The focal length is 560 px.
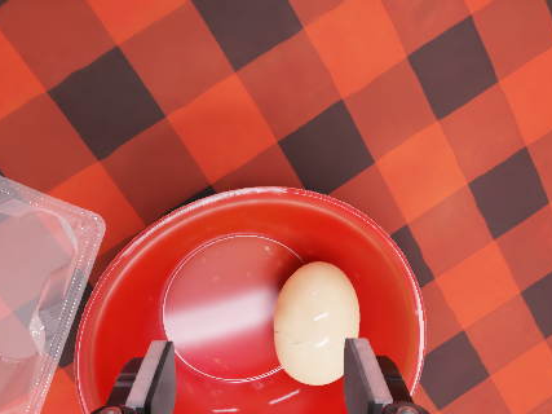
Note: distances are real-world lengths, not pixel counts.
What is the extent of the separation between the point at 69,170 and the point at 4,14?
0.075 meters

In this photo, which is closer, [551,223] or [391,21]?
[391,21]

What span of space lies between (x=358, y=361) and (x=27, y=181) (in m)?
0.189

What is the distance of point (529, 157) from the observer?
1.064 ft

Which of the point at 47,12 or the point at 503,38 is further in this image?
the point at 503,38

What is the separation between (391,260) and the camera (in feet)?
0.855

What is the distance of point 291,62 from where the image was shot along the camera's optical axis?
281mm

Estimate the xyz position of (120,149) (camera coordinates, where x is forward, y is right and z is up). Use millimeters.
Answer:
(273, -77, 28)

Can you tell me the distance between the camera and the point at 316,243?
29.9 centimetres

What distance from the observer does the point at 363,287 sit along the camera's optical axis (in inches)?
11.74

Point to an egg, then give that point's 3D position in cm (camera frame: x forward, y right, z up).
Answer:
(317, 307), at (27.0, 2.0, -4.8)

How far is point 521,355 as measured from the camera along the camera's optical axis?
358mm

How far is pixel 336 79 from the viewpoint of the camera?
0.288 metres

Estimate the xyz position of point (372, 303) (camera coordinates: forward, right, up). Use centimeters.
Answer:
(29.7, 5.1, -5.1)

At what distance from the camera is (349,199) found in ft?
1.005

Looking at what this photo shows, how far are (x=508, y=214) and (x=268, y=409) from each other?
179 millimetres

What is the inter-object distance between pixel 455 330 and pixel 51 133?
10.09 inches

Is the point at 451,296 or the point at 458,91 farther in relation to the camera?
the point at 451,296
